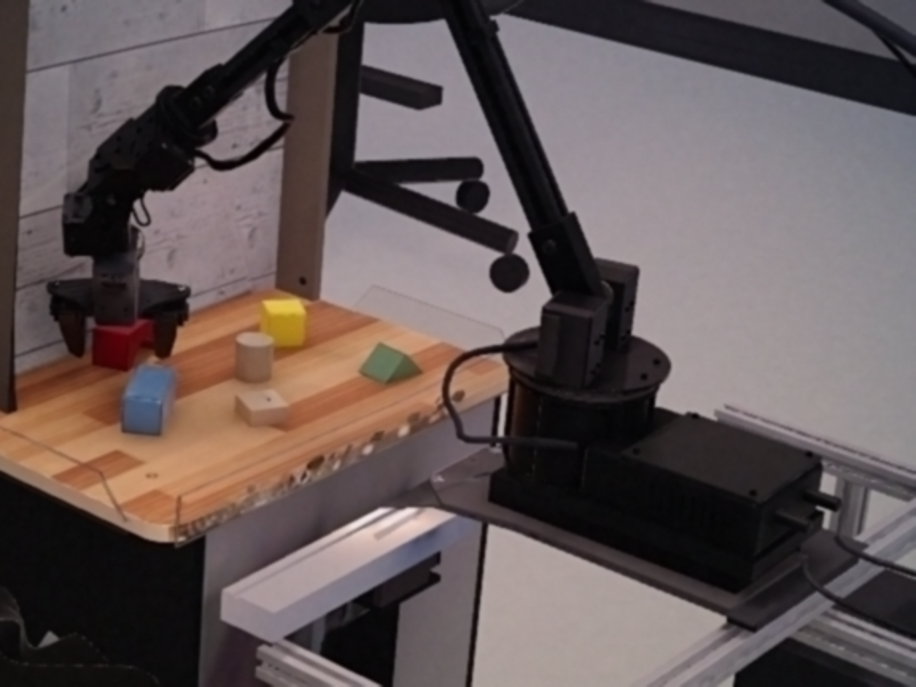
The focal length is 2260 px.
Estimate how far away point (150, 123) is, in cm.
148.1
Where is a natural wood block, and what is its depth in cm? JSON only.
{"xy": [269, 407], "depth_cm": 157.7}
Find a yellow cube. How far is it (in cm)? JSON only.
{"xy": [279, 323], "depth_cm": 170.6}
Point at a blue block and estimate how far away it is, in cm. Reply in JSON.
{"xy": [143, 393], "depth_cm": 155.0}
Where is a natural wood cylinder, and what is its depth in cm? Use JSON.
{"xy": [248, 360], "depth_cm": 164.3}
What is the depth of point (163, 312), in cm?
160.8
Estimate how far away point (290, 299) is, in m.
1.81
